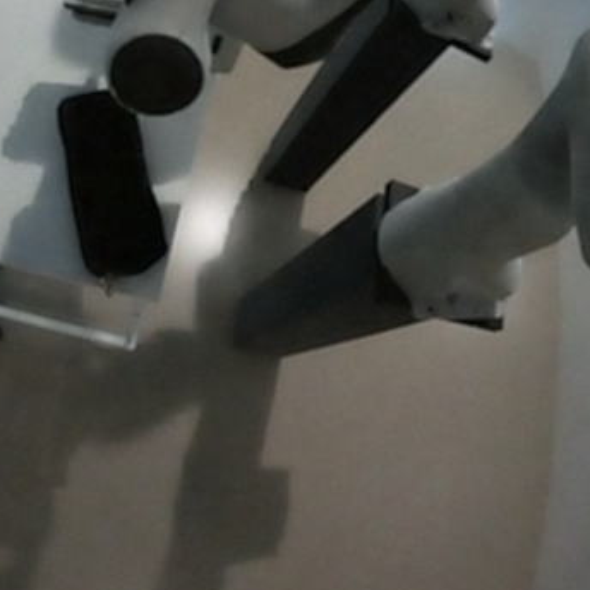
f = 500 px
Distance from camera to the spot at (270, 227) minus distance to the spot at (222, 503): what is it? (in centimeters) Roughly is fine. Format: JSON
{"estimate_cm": 20}
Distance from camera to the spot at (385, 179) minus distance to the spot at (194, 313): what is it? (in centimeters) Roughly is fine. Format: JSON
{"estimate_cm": 30}
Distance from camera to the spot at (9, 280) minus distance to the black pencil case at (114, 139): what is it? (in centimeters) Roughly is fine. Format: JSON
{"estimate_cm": 65}
